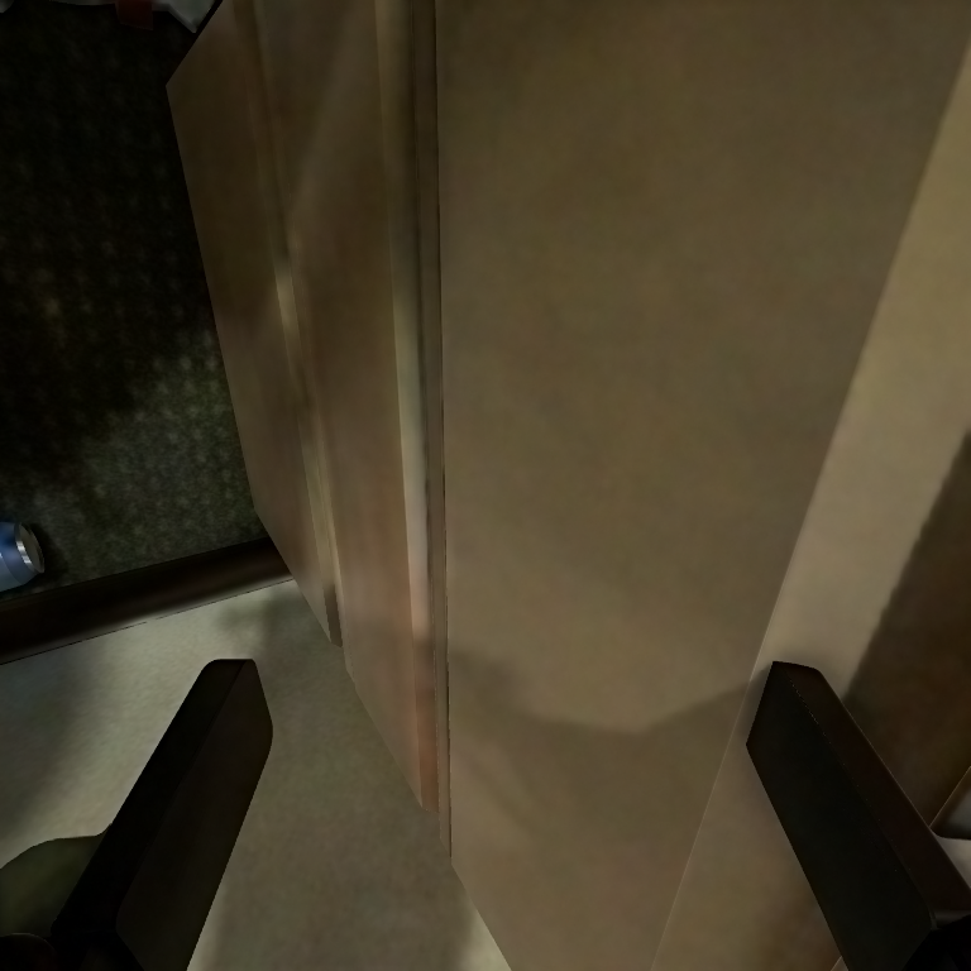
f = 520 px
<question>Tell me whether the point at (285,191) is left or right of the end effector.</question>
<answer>left</answer>
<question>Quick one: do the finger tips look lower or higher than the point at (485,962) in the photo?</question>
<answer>higher</answer>
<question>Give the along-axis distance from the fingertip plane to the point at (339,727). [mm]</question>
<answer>219mm</answer>
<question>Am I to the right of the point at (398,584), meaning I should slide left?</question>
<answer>yes</answer>
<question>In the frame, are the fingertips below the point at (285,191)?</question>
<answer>yes</answer>
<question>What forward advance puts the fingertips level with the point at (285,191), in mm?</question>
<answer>195mm</answer>
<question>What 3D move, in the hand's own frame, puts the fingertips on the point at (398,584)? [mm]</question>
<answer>left: 43mm, down: 75mm and forward: 109mm</answer>
